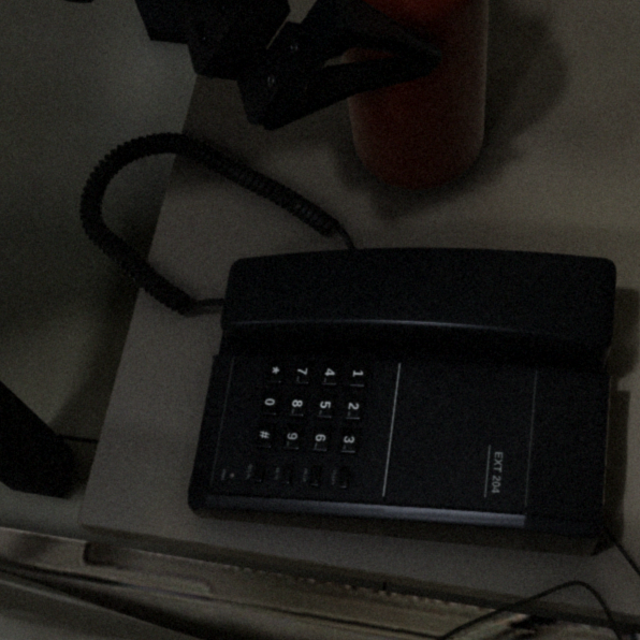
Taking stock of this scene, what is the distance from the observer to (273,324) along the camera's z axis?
57.6 centimetres

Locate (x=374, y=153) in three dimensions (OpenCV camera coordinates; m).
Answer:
(0.029, -0.089, 0.634)

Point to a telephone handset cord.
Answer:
[303,204]

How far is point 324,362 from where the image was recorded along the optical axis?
1.895 ft

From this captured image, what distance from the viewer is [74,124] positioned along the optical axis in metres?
1.150

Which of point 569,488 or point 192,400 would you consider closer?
point 569,488

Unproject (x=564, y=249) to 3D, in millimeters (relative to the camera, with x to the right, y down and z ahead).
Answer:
(131, -38, 634)

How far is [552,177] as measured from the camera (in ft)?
2.137

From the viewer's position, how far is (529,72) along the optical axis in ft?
2.227

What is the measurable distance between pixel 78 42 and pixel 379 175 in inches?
24.72

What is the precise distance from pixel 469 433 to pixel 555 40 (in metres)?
0.263

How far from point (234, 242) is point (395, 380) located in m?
0.141

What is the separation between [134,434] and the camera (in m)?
0.619

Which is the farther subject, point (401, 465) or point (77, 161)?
point (77, 161)

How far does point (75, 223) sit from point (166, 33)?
8.30 inches

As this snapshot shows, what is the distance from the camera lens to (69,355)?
1.055 meters

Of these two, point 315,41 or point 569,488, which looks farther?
point 569,488

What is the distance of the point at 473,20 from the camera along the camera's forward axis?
53.6 centimetres
